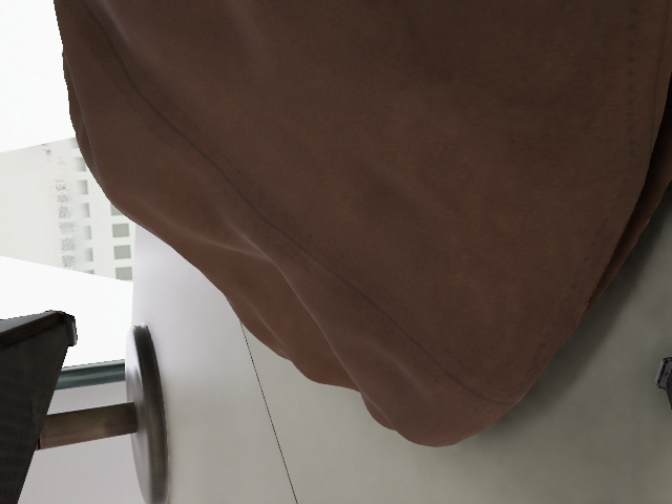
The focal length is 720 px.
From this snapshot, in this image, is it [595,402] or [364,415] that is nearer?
[595,402]

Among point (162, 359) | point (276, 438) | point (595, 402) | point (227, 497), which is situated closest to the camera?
point (595, 402)

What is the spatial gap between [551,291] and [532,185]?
18mm

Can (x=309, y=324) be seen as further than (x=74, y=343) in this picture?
Yes

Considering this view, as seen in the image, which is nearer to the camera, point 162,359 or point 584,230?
point 584,230

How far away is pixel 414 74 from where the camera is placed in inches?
3.61

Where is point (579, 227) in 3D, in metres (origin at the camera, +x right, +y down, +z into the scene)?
(0.032, -0.003, 0.095)

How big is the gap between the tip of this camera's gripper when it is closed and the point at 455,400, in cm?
2.5

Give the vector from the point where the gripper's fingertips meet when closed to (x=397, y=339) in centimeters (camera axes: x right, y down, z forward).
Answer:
(0.4, 0.2, 2.1)

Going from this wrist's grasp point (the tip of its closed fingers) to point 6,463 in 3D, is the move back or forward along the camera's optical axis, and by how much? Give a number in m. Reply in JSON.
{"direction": "back", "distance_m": 0.019}

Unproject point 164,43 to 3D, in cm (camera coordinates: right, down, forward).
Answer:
(-3.0, -3.6, 12.6)

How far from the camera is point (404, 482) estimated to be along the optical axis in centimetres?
19.3

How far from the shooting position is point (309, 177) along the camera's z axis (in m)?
0.118

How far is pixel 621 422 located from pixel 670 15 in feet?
0.212

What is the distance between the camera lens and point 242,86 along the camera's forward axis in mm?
118

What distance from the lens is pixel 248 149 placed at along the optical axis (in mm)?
127

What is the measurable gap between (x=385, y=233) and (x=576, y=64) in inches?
1.53

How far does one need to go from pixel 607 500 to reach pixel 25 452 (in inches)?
3.65

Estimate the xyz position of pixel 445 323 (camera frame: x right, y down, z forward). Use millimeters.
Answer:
(17, 11, 112)

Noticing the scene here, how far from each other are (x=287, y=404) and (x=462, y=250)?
0.194 meters

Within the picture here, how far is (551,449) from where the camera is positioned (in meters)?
0.135

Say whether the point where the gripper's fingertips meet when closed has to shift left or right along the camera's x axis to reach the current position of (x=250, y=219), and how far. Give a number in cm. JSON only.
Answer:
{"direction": "left", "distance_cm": 2.2}

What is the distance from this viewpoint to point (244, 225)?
0.443 ft

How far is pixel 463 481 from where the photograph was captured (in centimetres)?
16.5

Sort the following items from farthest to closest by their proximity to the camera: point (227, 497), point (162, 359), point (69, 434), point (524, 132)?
point (69, 434), point (162, 359), point (227, 497), point (524, 132)

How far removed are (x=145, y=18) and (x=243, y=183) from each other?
3.4 cm

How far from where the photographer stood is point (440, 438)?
0.136 metres
